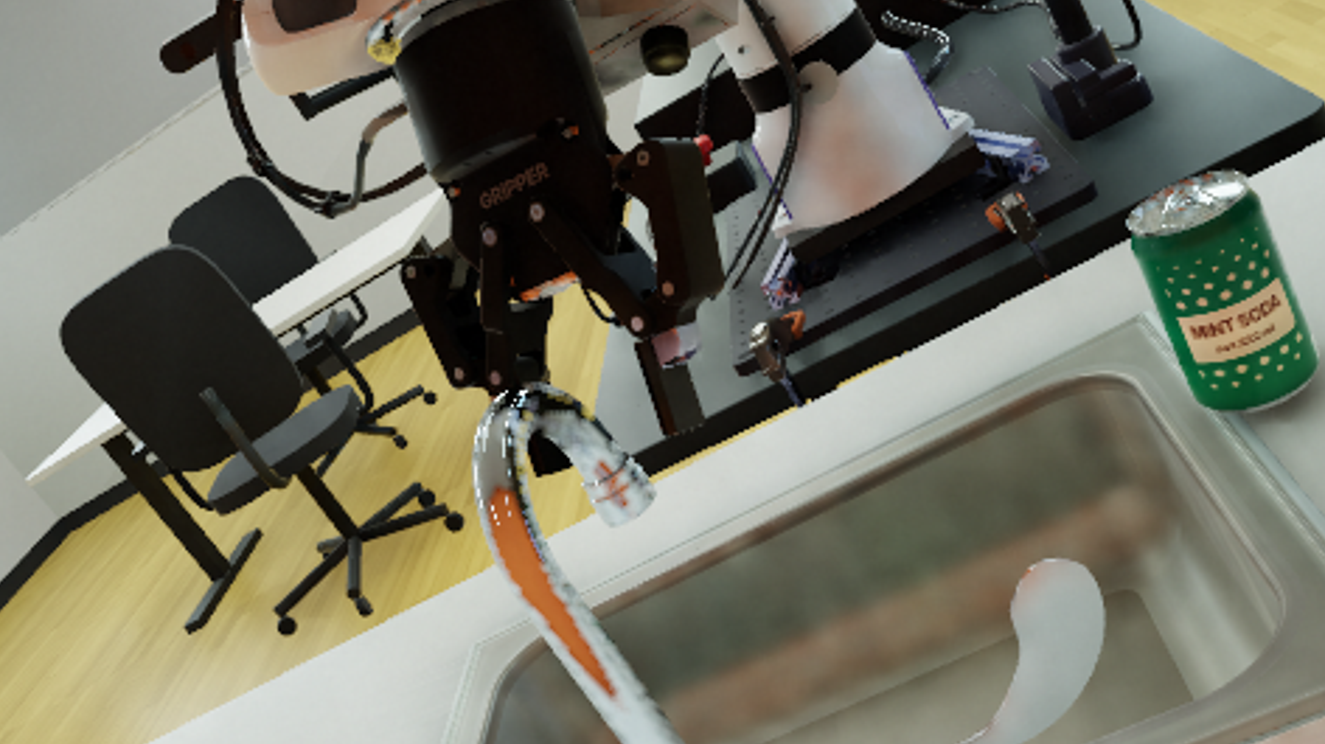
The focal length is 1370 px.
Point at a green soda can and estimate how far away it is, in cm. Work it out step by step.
Pixel: (1228, 293)
Opposite edges: (1179, 182), (1269, 406)
Span in pixels = √((1269 - 1179)² + (406 - 182)²) = 241 px
Real span ≈ 11.2 cm
Distance from the camera = focal length · real span / span in pixels = 1370 · 11.2 / 241 = 63.7 cm
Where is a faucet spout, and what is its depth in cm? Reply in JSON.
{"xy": [503, 489], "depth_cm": 43.9}
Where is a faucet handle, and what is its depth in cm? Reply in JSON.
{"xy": [1073, 624], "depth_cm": 45.5}
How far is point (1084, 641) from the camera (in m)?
0.457
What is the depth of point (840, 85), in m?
1.096
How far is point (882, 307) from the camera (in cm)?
106.8
